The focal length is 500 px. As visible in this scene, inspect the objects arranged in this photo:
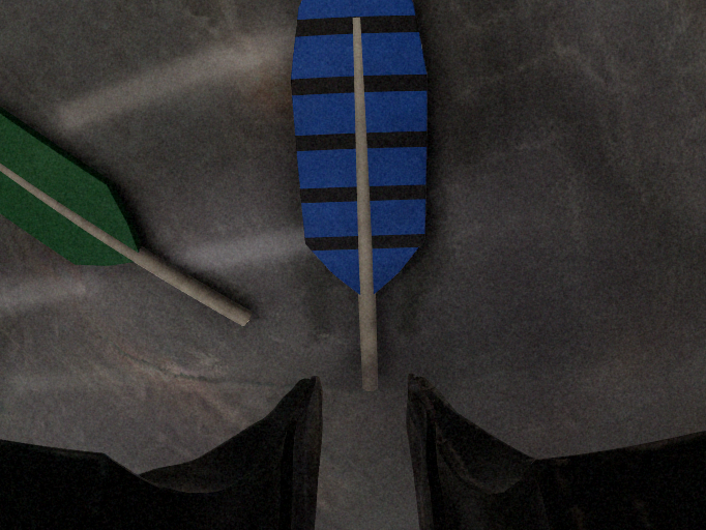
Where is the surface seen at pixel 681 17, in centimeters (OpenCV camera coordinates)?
(8.7, -6.5, 10.0)

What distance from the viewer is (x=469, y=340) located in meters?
0.156

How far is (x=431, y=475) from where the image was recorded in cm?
9.1

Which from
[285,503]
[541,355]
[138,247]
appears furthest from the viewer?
[541,355]

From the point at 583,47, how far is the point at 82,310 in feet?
0.564

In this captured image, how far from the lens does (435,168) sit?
0.413ft

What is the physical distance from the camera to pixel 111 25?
0.347 ft

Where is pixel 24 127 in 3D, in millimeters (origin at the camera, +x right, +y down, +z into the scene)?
(-93, -37, 116)

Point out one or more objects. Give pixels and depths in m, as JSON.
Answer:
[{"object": "green feather", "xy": [87, 204], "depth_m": 0.127}, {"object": "blue feather", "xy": [374, 87], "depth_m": 0.111}]

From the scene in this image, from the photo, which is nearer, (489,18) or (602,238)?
(489,18)

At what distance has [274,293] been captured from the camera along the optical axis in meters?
0.147

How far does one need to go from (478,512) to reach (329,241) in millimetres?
90

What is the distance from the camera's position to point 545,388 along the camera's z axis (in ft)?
0.553

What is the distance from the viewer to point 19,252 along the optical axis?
14.1 cm

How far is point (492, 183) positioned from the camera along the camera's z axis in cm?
12.8

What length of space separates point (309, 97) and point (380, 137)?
0.020 meters

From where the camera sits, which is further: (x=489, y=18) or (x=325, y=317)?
(x=325, y=317)

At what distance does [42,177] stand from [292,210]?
7.4 centimetres
